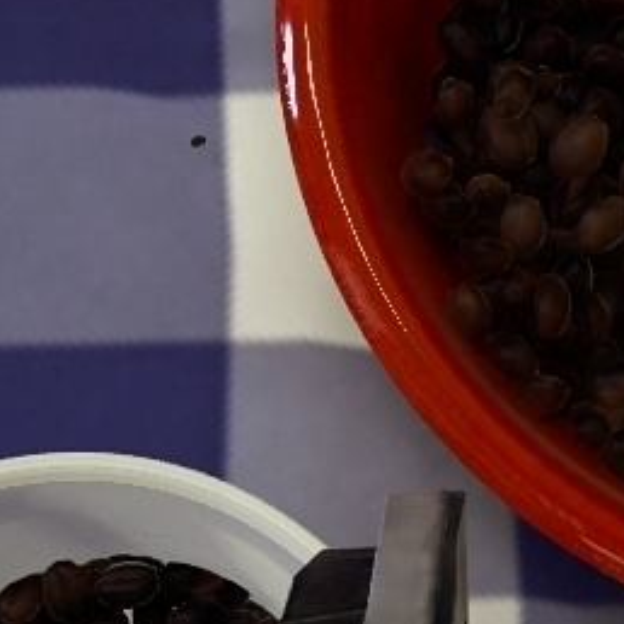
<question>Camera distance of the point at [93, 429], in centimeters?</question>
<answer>Roughly 28.6 centimeters from the viewpoint.</answer>
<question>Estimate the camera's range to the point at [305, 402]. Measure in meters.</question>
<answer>The depth is 0.287 meters.</answer>
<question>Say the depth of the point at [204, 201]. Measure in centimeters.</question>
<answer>I'd say 29.2 centimeters.</answer>
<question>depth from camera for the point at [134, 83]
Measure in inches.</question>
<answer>About 11.6 inches from the camera.</answer>
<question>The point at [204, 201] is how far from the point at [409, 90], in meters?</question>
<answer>~0.038 meters</answer>
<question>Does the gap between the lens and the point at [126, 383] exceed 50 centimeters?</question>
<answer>No.</answer>
